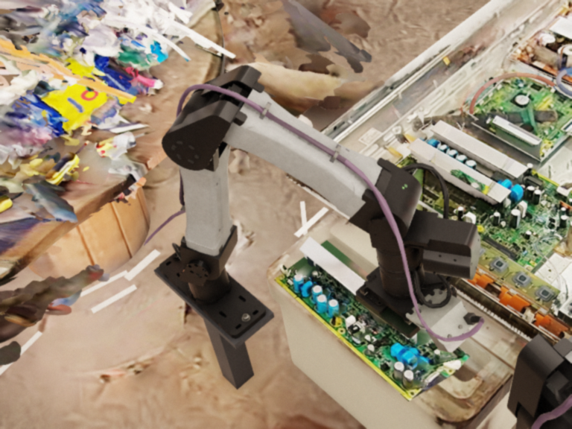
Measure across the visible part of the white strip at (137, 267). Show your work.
Real size ~ 9.0 cm
Edge pixels: (126, 278), (157, 251)
Apparent size = sqrt((157 - 126)**2 + (278 - 251)**2) = 41 px
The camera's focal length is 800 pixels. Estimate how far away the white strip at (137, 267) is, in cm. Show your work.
Distance from the camera = focal length * real size / apparent size = 800 * 9.0 / 41 = 175.6 cm
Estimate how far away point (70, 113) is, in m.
1.264
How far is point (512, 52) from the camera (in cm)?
154.0
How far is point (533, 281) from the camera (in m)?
1.174
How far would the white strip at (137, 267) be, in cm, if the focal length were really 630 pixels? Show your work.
Distance from the camera = focal length * real size / apparent size = 630 * 9.0 / 41 = 138.3 cm
